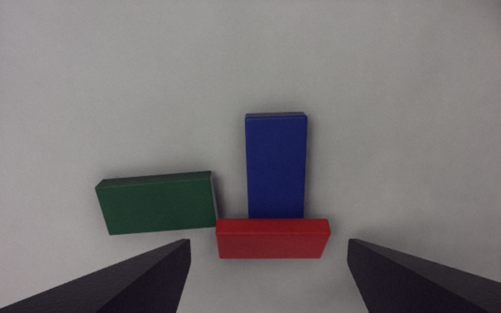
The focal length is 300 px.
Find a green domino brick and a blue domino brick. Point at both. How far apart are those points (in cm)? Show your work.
Green domino brick: at (153, 212), depth ≈ 11.4 cm
Blue domino brick: at (282, 171), depth ≈ 10.9 cm
Difference across the image ≈ 5.0 cm
Depth difference = 11.4 - 10.9 = 0.5 cm
Distance = sqrt(difference across the image^2 + depth difference^2) = sqrt(5.0^2 + 0.5^2) = 5.0 cm
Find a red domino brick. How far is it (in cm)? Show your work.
Position in the image: (279, 236)
Edges: (216, 238), (329, 238)
Size in pixels = 329 - 216 = 113 px
True size ≈ 4.2 cm
Depth = focal length * true size / size in pixels = 300 * 4.2 / 113 = 11.2 cm
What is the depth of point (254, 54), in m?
0.10
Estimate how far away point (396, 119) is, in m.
0.11
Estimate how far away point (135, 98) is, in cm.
10.6
